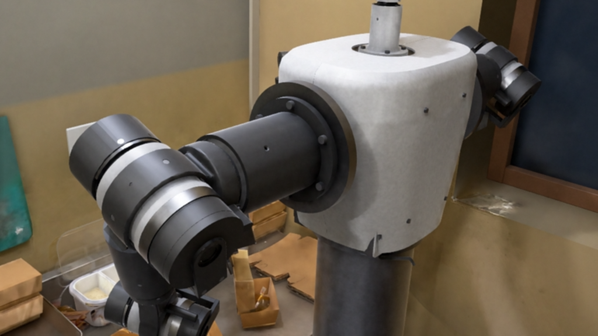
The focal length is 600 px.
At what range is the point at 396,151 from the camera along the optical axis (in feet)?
2.548

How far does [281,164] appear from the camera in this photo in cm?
68.7

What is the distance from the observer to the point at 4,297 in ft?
3.823

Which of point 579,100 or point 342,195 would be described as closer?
point 342,195

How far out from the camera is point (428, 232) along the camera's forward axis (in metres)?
0.917

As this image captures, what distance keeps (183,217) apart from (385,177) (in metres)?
0.320

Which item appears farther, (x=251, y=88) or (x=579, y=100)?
(x=251, y=88)

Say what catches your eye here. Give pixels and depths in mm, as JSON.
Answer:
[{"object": "brown box", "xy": [20, 317], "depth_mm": 1207}, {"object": "flattened brown cardboard boxes", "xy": [273, 257], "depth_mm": 1661}]

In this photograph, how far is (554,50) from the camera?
138.3cm

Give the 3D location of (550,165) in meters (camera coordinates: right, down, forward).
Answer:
(0.614, -0.006, 1.463)

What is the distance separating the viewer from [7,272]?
1212 mm

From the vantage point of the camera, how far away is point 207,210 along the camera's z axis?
570 mm

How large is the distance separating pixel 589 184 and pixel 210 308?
0.953 metres

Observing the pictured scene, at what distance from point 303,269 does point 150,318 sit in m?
0.747

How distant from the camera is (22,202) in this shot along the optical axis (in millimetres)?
1313

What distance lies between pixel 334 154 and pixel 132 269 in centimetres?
29.7

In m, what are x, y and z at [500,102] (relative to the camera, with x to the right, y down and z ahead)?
(0.376, -0.121, 1.117)

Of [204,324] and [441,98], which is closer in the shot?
[441,98]
